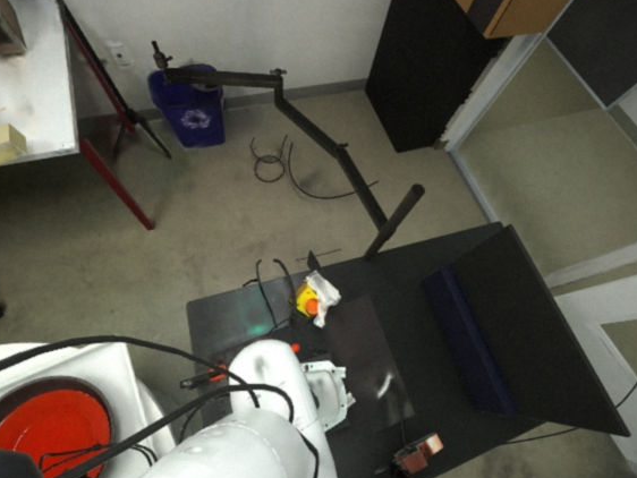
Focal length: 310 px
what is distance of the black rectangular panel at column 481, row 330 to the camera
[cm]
75.6

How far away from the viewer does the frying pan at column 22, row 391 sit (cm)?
77.4

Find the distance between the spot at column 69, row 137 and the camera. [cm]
108.8

